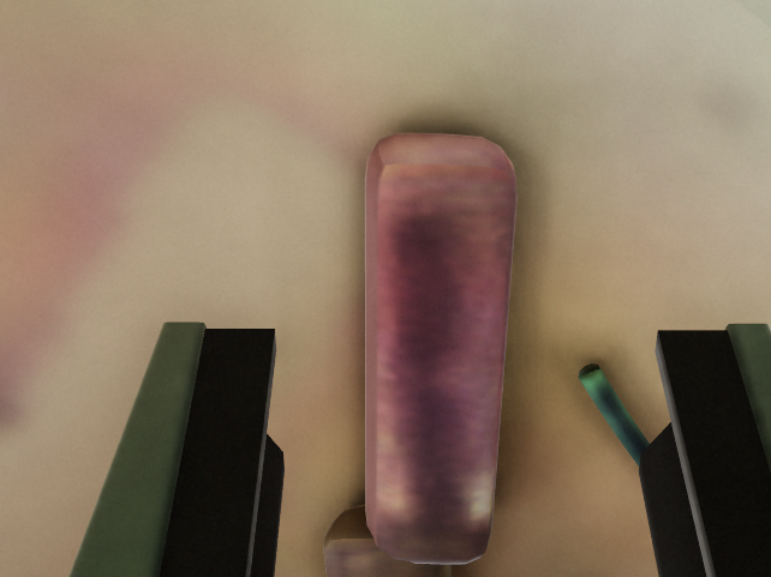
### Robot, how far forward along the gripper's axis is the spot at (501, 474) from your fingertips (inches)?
1.2 in

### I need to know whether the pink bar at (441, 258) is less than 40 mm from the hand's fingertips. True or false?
True

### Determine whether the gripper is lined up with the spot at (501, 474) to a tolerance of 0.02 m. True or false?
False

